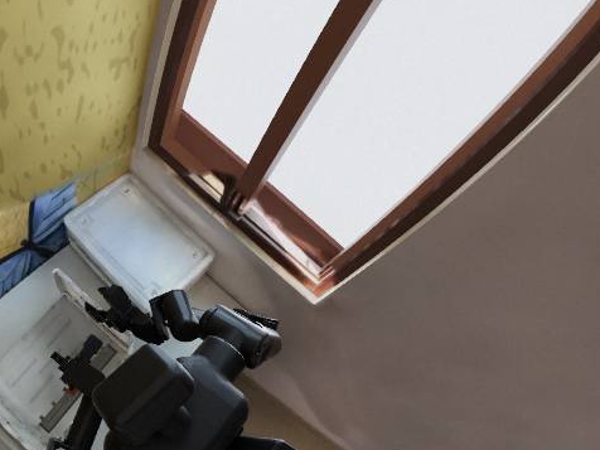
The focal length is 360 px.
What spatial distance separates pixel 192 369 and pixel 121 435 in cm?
19.0

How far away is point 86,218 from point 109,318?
503 millimetres

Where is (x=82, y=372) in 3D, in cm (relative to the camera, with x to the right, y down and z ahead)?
(-54.5, 38.5, 73.4)

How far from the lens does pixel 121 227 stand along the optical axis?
3.881 ft

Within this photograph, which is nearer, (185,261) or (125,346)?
(125,346)

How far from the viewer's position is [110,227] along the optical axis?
45.69 inches

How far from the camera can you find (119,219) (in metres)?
1.192

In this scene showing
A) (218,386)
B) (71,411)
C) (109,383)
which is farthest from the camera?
(71,411)

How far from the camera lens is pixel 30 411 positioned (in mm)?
820

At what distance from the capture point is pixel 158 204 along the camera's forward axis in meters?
1.287

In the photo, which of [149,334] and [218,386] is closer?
[218,386]

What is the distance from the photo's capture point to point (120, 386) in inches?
17.12

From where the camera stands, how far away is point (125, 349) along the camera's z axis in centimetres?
110.7

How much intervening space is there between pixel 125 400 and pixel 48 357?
2.755 ft

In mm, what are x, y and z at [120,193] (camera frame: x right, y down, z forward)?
(-690, -120, 1245)

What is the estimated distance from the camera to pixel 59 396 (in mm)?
903

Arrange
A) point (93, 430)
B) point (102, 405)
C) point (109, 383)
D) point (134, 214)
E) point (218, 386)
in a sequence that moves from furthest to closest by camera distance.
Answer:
point (134, 214) > point (93, 430) > point (218, 386) > point (109, 383) > point (102, 405)

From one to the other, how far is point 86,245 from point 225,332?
2.378ft

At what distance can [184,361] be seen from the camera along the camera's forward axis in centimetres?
57.9

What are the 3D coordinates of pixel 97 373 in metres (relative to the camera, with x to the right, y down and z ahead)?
(-0.504, 0.385, 0.746)

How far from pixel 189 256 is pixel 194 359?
0.717m

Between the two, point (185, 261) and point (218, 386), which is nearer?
point (218, 386)

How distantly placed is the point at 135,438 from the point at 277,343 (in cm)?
49.2
